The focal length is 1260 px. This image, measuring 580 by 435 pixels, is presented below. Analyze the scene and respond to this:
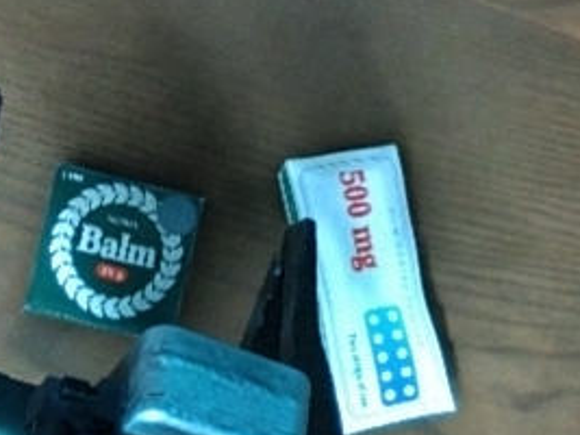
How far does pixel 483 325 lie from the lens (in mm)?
586

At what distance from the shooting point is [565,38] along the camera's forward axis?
0.616 metres

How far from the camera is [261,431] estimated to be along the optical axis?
26.9cm

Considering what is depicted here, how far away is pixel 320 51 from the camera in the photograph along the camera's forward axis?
0.588 metres

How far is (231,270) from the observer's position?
564 millimetres

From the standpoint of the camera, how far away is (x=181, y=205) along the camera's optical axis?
53.8 centimetres

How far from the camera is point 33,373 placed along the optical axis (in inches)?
21.25

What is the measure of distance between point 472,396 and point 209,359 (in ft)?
1.077

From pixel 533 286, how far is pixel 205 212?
15.9 cm

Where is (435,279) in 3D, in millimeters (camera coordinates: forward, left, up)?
(584, -67, -29)

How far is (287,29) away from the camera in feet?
1.924

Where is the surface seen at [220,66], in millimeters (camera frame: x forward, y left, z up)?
(577, 31, 68)

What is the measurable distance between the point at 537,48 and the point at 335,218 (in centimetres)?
14.4

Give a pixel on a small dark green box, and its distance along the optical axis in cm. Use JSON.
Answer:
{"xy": [109, 235], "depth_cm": 52.8}
